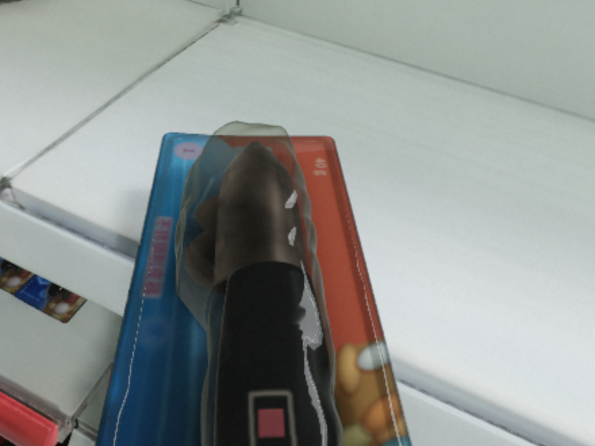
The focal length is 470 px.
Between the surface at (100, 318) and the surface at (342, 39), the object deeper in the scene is the surface at (100, 318).
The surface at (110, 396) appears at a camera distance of 12cm.
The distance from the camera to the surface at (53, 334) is 49cm.
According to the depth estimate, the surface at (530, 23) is 37cm from the camera.
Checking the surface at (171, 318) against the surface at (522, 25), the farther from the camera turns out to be the surface at (522, 25).
